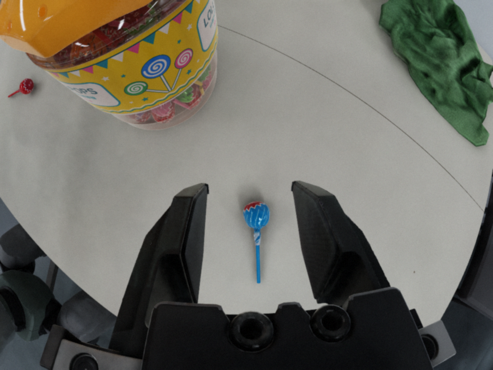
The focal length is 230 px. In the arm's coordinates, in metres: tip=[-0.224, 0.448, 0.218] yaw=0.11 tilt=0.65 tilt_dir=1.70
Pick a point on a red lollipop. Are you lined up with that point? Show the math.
Red lollipop: pixel (28, 84)
Going straight down, the gripper lands at: (243, 198)
Gap right in the picture ~ -0.348 m
Gap up in the picture ~ 0.177 m
Picture right, in the arm's axes = (cos(yaw), sin(yaw)) = (cos(0.11), sin(0.11)) = (0.994, 0.110)
Picture up, in the arm's axes = (-sin(yaw), cos(yaw)) = (-0.110, 0.994)
Move = gap right * picture right + gap up * picture up = -0.348 * (0.994, 0.110) + 0.177 * (-0.110, 0.994) = (-0.365, 0.138) m
New position = tip + move = (-0.224, 0.448) + (-0.365, 0.138) = (-0.589, 0.586) m
Length of the move = sqrt((-0.365)**2 + 0.138**2) = 0.390 m
Lined up (within 0.02 m)? 0.390 >= 0.02, so no
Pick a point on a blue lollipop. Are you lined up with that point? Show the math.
Blue lollipop: pixel (260, 217)
Going straight down, the gripper lands at: (243, 198)
Gap right in the picture ~ 0.016 m
Gap up in the picture ~ -0.019 m
Picture right, in the arm's axes = (cos(yaw), sin(yaw)) = (cos(0.11), sin(0.11)) = (0.994, 0.110)
Picture up, in the arm's axes = (-sin(yaw), cos(yaw)) = (-0.110, 0.994)
Move = gap right * picture right + gap up * picture up = 0.016 * (0.994, 0.110) + (-0.019) * (-0.110, 0.994) = (0.018, -0.017) m
New position = tip + move = (-0.224, 0.448) + (0.018, -0.017) = (-0.206, 0.431) m
Length of the move = sqrt(0.018**2 + (-0.017)**2) = 0.025 m
Lined up (within 0.02 m)? 0.025 >= 0.02, so no
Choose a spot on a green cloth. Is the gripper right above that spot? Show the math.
Green cloth: pixel (445, 58)
Going straight down, the gripper lands at: (243, 198)
Gap right in the picture ~ 0.309 m
Gap up in the picture ~ 0.204 m
Picture right, in the arm's axes = (cos(yaw), sin(yaw)) = (cos(0.11), sin(0.11)) = (0.994, 0.110)
Picture up, in the arm's axes = (-sin(yaw), cos(yaw)) = (-0.110, 0.994)
Move = gap right * picture right + gap up * picture up = 0.309 * (0.994, 0.110) + 0.204 * (-0.110, 0.994) = (0.285, 0.237) m
New position = tip + move = (-0.224, 0.448) + (0.285, 0.237) = (0.061, 0.685) m
Length of the move = sqrt(0.285**2 + 0.237**2) = 0.371 m
Lined up (within 0.02 m)? 0.371 >= 0.02, so no
